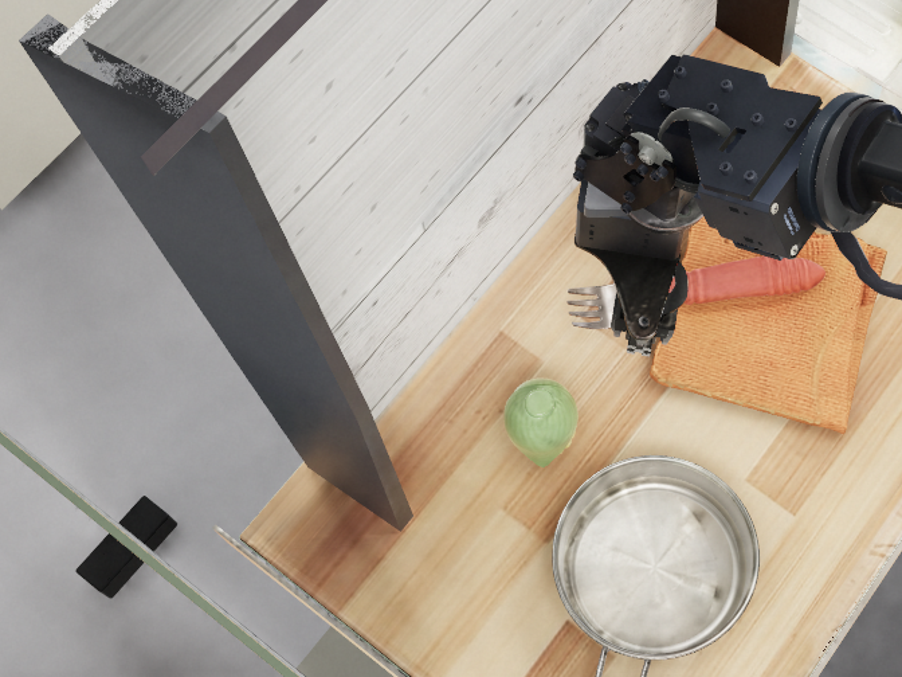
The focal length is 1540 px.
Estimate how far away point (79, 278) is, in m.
1.35
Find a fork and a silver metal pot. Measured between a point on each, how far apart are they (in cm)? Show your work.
Fork: pixel (736, 273), depth ≈ 78.4 cm
Silver metal pot: pixel (634, 543), depth ≈ 74.5 cm
Difference across the image ≈ 13.9 cm
Depth difference = 78.4 - 74.5 = 3.9 cm
Straight-line distance = √(difference across the image² + depth difference²) = √(13.9² + 3.9²) = 14.4 cm
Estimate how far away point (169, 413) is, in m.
1.30
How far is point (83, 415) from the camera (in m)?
1.30
